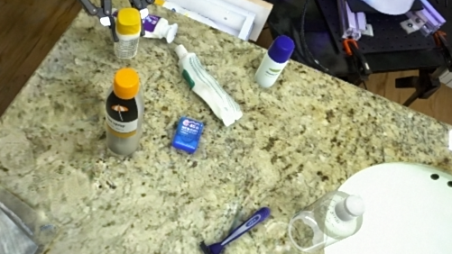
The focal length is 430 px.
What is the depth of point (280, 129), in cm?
73.6
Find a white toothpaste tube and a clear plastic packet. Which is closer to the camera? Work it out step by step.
White toothpaste tube: pixel (219, 95), depth ~ 72.2 cm
Clear plastic packet: pixel (16, 224), depth ~ 58.6 cm
Compare the depths: 58.6 < 72.2
Closer to the camera: clear plastic packet
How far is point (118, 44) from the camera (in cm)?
65.1
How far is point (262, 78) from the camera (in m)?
0.757
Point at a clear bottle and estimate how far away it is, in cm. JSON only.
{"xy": [304, 228], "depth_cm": 58.8}
